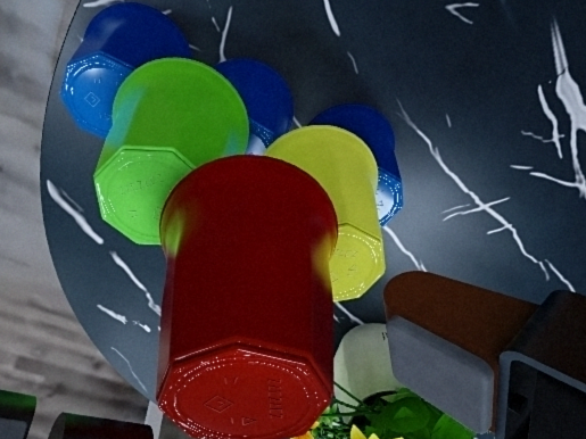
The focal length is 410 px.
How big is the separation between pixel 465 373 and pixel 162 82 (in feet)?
0.567

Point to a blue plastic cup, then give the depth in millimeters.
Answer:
(126,43), 220 millimeters

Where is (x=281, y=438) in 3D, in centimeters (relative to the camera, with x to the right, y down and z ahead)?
(-0.4, 6.5, 12.1)

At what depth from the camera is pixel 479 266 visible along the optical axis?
409 millimetres

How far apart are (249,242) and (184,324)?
0.100 ft

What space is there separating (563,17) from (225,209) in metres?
0.280

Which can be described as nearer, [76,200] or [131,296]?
[76,200]

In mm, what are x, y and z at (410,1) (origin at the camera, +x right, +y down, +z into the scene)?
(74, -139, 272)

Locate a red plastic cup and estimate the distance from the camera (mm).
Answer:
(253, 224), 129 mm

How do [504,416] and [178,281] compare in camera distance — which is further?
[178,281]

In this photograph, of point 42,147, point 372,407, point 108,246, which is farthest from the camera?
point 372,407

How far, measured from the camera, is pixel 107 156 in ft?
0.516

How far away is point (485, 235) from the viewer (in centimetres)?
38.7

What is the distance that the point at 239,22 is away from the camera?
269 millimetres

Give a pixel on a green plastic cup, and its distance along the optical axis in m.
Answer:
(134, 177), 0.156 m

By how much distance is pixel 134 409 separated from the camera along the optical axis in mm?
1757

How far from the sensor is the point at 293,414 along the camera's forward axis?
0.115 m

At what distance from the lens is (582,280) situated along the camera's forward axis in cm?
42.8

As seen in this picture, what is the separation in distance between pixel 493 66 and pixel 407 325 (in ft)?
0.879

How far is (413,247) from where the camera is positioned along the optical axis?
38.9cm
